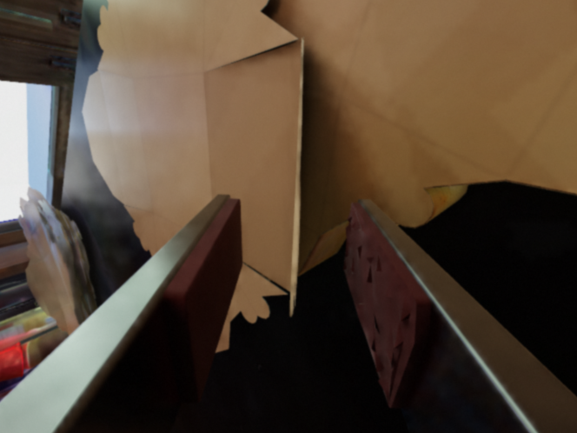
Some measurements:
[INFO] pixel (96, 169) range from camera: 41.4 cm
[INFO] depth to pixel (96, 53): 32.8 cm
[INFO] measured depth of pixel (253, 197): 16.9 cm
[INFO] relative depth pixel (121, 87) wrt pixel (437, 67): 14.1 cm
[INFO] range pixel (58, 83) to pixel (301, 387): 60.6 cm
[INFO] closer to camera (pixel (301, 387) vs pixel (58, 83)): pixel (301, 387)
